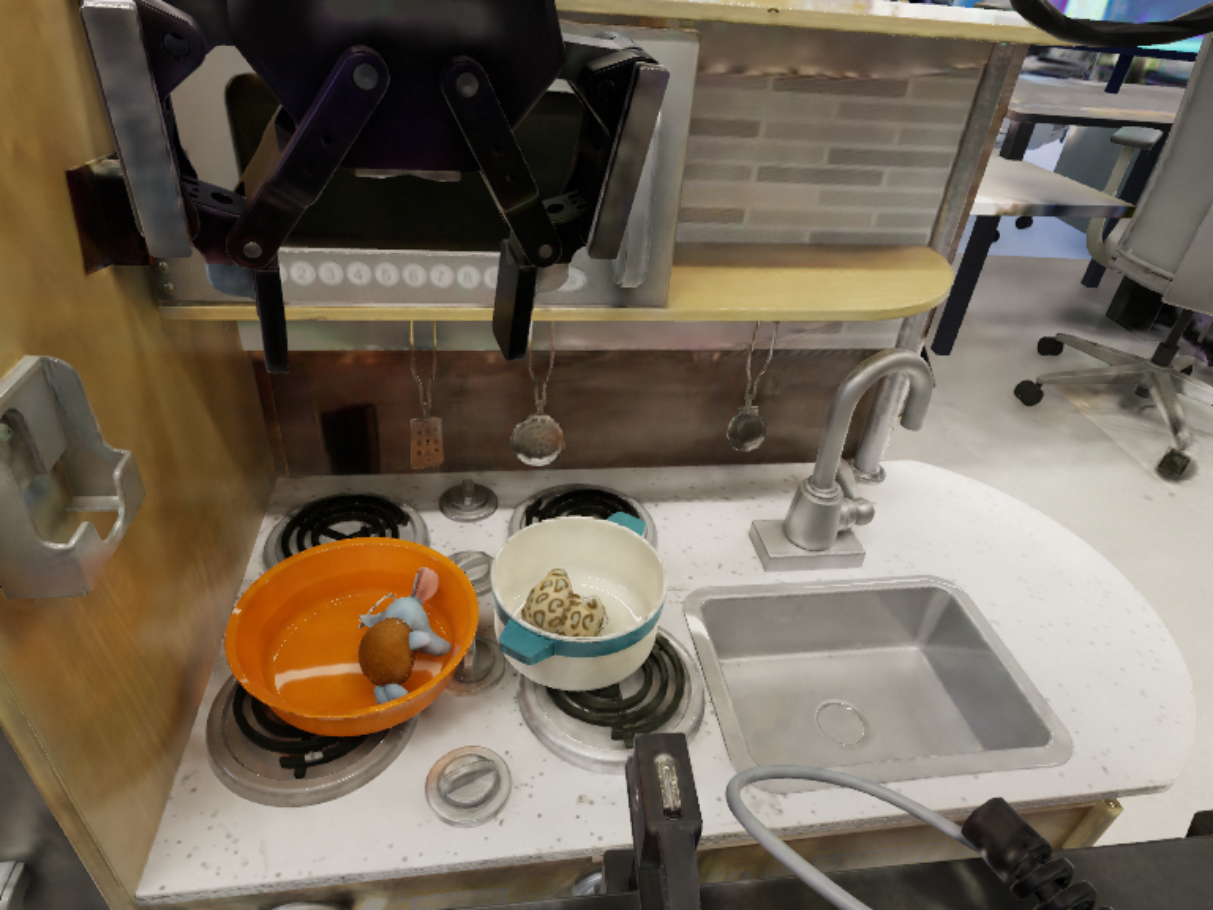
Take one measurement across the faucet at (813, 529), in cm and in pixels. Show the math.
True span ~ 8.7 cm
Edge pixels: (755, 551), (849, 516)
Span in pixels = sqrt((849 - 755)**2 + (551 - 516)**2) = 100 px
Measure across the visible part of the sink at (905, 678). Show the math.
True span ~ 25.2 cm
Edge pixels: (707, 689), (1024, 672)
Span in pixels = sqrt((1024 - 707)**2 + (689 - 672)**2) = 317 px
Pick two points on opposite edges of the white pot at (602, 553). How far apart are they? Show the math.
True span ~ 13.2 cm
Edge pixels: (573, 516), (588, 690)
Span in pixels = sqrt((588 - 573)**2 + (690 - 516)**2) = 175 px
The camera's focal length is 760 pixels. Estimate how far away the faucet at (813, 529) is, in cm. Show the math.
Depth = focal length * true span / span in pixels = 760 * 8.7 / 100 = 66.1 cm
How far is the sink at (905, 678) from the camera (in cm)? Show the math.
Depth = focal length * true span / span in pixels = 760 * 25.2 / 317 = 60.4 cm
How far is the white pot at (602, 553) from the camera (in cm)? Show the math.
Depth = focal length * true span / span in pixels = 760 * 13.2 / 175 = 57.3 cm
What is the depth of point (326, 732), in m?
0.474
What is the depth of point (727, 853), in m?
0.489
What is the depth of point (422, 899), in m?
0.466
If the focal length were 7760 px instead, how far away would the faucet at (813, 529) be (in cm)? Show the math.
Depth = focal length * true span / span in pixels = 7760 * 8.7 / 100 = 675.1 cm
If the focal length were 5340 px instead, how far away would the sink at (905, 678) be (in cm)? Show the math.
Depth = focal length * true span / span in pixels = 5340 * 25.2 / 317 = 424.5 cm
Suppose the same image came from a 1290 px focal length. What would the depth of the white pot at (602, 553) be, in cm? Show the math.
Depth = focal length * true span / span in pixels = 1290 * 13.2 / 175 = 97.3 cm
